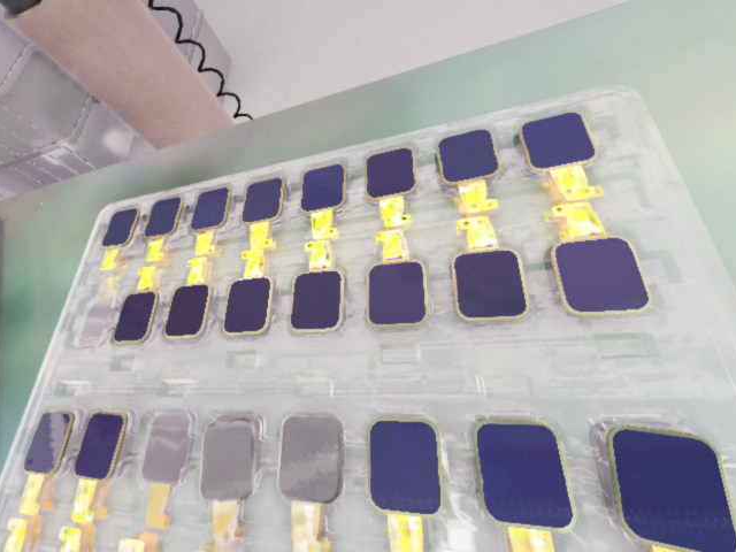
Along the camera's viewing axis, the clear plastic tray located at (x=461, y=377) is 160mm out.
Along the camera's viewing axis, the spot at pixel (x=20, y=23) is 375mm out.
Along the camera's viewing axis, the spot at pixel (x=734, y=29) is 211mm out.
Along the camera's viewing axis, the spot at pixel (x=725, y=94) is 197mm out.
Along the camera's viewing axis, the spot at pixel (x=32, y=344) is 268mm out.
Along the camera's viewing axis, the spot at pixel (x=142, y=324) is 225mm out.
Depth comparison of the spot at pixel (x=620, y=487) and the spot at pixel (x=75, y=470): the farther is the spot at pixel (x=75, y=470).
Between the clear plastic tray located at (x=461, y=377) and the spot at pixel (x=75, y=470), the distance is 250mm.
